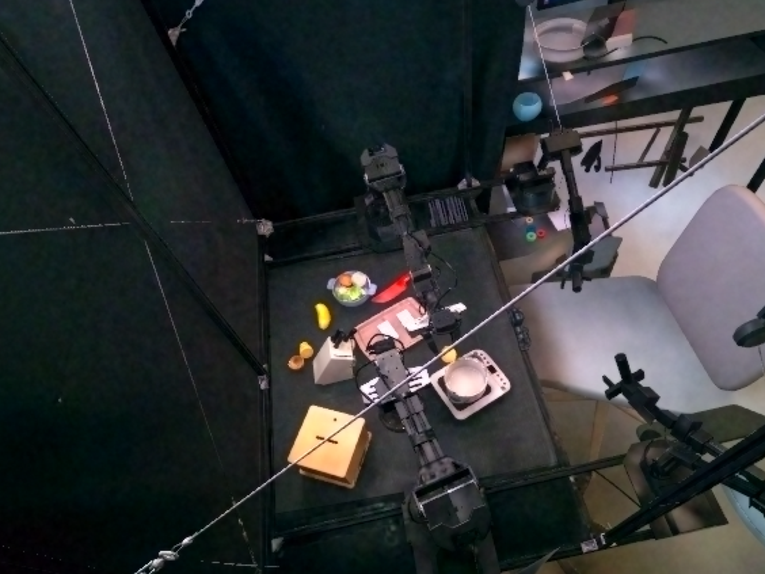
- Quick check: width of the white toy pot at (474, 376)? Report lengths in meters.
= 0.12
